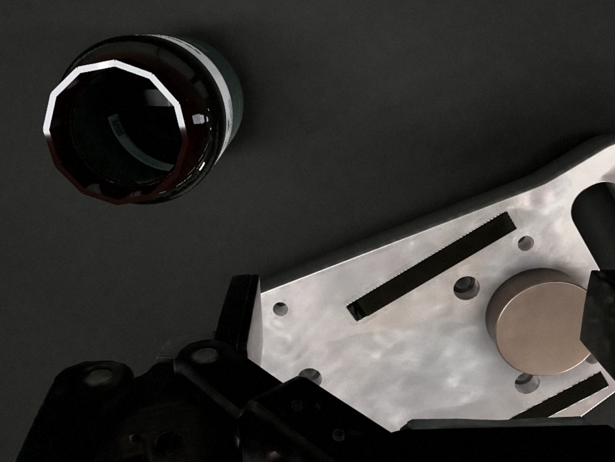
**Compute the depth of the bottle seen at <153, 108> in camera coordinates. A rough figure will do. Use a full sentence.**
The estimated depth of the bottle seen at <153, 108> from the camera is 30 cm.

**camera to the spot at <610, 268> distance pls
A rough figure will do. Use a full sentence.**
Along the camera's viewing axis, the spot at <610, 268> is 33 cm out.

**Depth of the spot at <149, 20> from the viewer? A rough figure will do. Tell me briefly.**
The spot at <149, 20> sits 29 cm from the camera.

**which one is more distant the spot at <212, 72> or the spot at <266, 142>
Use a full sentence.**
Of the two, the spot at <212, 72> and the spot at <266, 142>, the farther is the spot at <266, 142>.

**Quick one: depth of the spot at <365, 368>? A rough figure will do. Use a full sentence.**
Seen from the camera, the spot at <365, 368> lies at a depth of 33 cm.

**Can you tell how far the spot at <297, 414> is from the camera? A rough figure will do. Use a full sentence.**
From the lens, the spot at <297, 414> is about 9 cm away.

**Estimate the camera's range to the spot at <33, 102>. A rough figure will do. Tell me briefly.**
The camera depth at the spot at <33, 102> is 30 cm.

